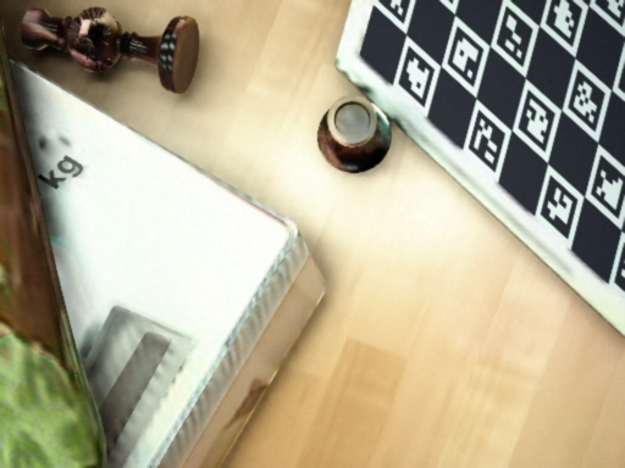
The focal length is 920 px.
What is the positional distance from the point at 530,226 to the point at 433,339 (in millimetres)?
60

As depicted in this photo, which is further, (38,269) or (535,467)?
(535,467)

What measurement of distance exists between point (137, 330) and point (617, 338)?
0.626 feet

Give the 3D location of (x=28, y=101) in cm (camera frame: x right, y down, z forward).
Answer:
(-10.7, -5.0, 34.8)

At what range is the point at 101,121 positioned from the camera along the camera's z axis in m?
0.345

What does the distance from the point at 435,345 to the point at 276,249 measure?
0.260ft

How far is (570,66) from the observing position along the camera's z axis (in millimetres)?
377

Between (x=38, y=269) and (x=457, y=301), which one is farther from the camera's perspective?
(x=457, y=301)

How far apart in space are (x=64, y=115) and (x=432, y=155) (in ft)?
0.480

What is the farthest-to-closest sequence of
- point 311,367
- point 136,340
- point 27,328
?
1. point 311,367
2. point 136,340
3. point 27,328

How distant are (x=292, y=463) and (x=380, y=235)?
100 millimetres

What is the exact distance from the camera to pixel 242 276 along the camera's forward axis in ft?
1.147

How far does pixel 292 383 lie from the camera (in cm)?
37.9

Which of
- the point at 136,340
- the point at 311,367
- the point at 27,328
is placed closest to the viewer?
the point at 27,328

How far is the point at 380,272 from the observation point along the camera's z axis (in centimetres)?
38.1

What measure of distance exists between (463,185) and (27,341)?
17.9 centimetres

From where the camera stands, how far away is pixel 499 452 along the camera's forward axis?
370mm

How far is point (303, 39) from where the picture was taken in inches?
15.48

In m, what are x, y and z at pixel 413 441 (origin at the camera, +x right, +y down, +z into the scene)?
(0.041, 0.084, 0.373)

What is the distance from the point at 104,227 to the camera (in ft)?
1.127

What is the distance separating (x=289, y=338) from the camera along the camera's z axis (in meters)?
0.370

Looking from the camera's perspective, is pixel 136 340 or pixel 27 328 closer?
pixel 27 328

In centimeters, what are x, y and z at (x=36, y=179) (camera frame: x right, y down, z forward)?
(-9.9, -2.0, 33.1)
